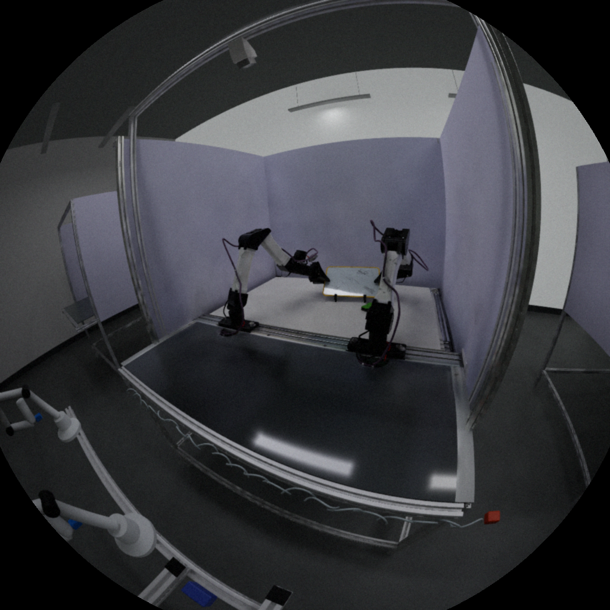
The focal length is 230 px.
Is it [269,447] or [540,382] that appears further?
[540,382]

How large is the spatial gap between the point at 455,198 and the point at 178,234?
4.334 feet

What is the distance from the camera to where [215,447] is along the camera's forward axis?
44.6 cm

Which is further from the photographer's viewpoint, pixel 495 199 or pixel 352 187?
pixel 352 187

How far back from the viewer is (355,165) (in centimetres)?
123.9

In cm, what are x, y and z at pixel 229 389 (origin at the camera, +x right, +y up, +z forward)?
(-22.2, -24.8, 62.7)

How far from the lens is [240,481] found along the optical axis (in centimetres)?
97.8

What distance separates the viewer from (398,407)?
512mm

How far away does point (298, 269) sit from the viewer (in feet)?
3.823

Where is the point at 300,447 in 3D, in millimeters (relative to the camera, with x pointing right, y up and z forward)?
(-10, -309, 436)

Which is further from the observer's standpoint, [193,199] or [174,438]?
[174,438]

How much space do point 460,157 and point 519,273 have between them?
70.3 centimetres

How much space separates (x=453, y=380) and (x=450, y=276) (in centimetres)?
68.4

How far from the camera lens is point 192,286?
109.7 cm

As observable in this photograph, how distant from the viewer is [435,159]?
3.336 ft

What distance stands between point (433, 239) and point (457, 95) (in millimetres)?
874

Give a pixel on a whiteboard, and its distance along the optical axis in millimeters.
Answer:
(364, 276), 1227 millimeters

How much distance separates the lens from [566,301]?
0.883 meters
